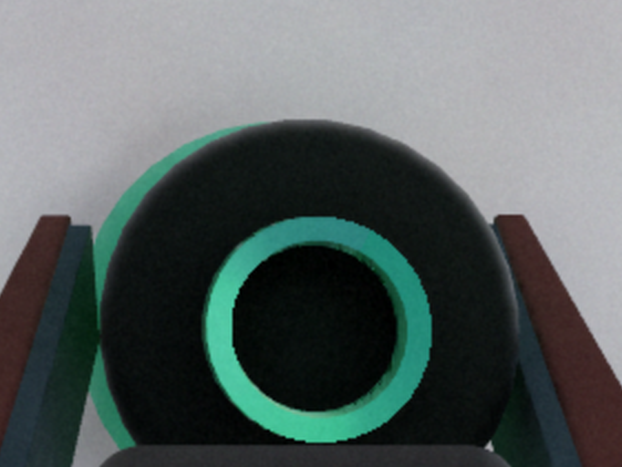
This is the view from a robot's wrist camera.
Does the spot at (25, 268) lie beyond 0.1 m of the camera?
yes
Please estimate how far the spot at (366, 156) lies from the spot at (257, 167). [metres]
around 0.012 m
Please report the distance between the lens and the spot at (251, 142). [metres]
around 0.144 m
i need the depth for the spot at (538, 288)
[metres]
around 0.162 m
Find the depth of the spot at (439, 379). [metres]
around 0.140 m
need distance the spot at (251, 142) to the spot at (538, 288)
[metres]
around 0.043 m
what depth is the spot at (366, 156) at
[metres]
around 0.141 m
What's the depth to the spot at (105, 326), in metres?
around 0.145 m
